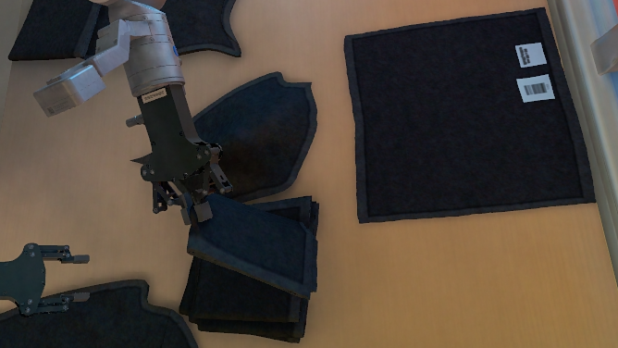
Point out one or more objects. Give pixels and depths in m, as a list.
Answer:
- folded black cloth (265, 247): 0.592 m

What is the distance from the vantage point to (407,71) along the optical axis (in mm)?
791

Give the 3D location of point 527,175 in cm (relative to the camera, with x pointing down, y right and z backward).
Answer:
(0.2, 29.8, -70.9)

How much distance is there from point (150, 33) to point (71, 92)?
0.14 meters

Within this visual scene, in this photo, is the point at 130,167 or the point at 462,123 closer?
the point at 462,123

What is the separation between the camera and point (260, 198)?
768 mm

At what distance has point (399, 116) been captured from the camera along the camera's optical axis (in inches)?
30.29

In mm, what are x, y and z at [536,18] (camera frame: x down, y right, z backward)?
(-234, 343, -784)

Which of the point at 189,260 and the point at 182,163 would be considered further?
the point at 189,260

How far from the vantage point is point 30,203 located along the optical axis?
0.83 meters

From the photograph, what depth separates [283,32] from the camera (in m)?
0.86

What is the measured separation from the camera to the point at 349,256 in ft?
2.35

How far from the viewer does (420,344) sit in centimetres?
66.6

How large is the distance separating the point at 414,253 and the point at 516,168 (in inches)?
7.22

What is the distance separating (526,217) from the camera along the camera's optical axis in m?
0.69

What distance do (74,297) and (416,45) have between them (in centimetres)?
60.5

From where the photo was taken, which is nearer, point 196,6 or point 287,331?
point 287,331

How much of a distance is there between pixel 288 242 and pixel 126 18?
299 mm
